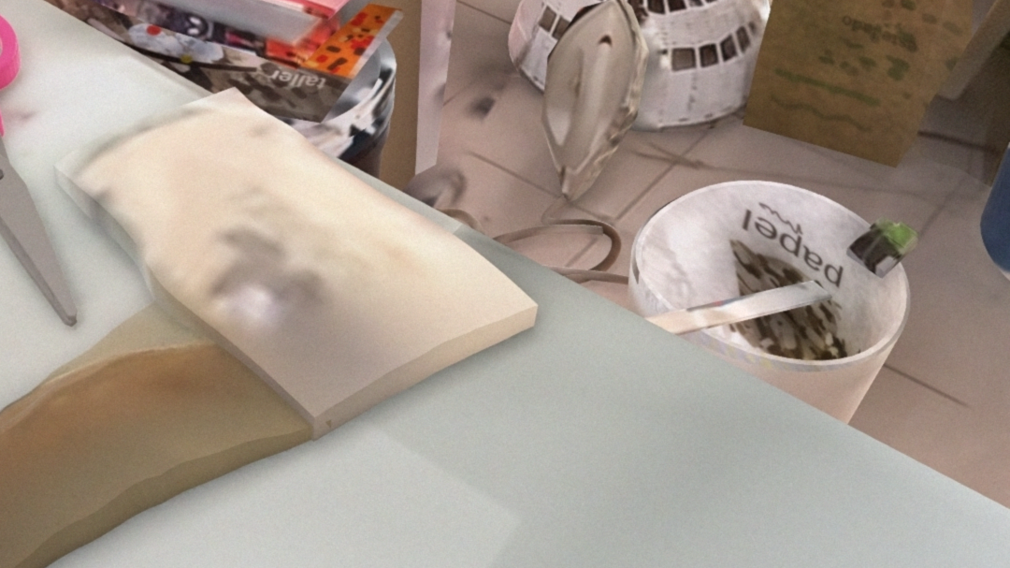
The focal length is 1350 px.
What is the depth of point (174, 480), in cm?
33.2
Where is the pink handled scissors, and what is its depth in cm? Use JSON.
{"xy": [15, 213], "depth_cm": 40.7}
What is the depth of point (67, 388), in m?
0.345
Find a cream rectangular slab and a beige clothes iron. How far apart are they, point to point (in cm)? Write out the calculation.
Cream rectangular slab: pixel (202, 198), depth: about 39.7 cm
Beige clothes iron: pixel (583, 126), depth: about 168.0 cm
Difference across the image: about 28.6 cm
Depth difference = 168.0 - 39.7 = 128.3 cm
Distance = sqrt(difference across the image^2 + depth difference^2) = sqrt(28.6^2 + 128.3^2) = 131.4 cm
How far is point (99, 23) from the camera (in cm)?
138.9
